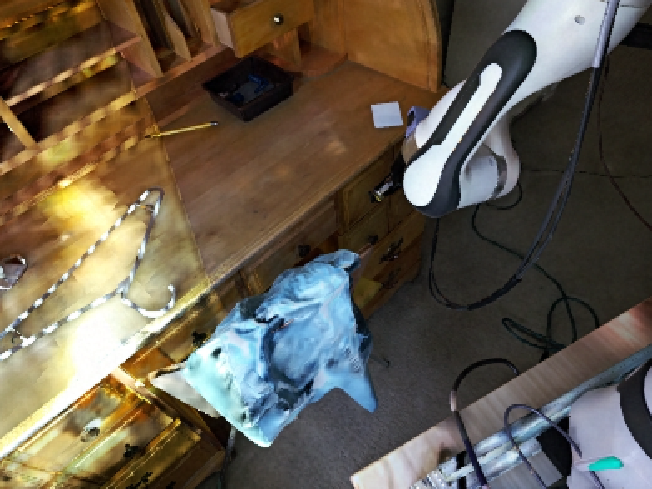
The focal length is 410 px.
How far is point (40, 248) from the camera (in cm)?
80.3
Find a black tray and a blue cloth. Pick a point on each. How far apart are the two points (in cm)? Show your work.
Black tray: pixel (260, 105), depth ≈ 94.6 cm
Blue cloth: pixel (318, 355), depth ≈ 62.3 cm
Difference in the image plane ≈ 51.5 cm
Depth difference = 94.6 - 62.3 = 32.3 cm
Total distance = sqrt(difference in the image plane^2 + depth difference^2) = sqrt(51.5^2 + 32.3^2) = 60.8 cm
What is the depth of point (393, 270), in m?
1.31
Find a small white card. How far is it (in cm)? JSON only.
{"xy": [388, 118], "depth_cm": 89.8}
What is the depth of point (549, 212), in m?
0.35
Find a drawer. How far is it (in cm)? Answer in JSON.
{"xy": [142, 426], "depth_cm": 82.3}
